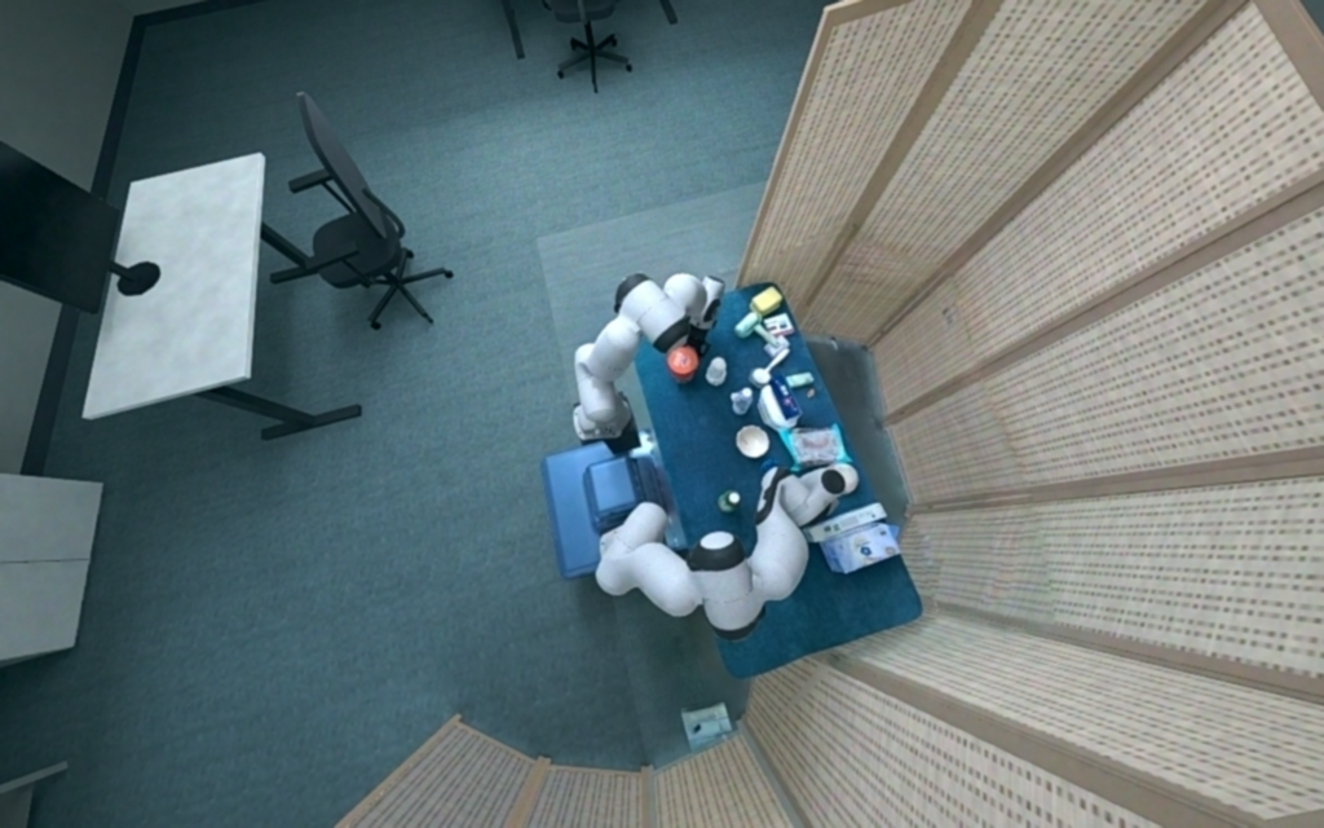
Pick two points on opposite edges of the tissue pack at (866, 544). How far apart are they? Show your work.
Real size ≈ 24.0 cm
Edges: (826, 559), (897, 533)
Size in pixels = sqrt((897 - 826)^2 + (559 - 533)^2) = 76 px
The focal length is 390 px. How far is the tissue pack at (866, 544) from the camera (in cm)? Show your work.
Depth = focal length * real size / size in pixels = 390 * 24.0 / 76 = 123.2 cm
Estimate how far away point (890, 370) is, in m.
2.194
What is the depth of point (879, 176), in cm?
137.1
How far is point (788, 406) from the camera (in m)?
1.349
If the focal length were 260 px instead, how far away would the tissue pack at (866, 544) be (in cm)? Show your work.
Depth = focal length * real size / size in pixels = 260 * 24.0 / 76 = 82.1 cm
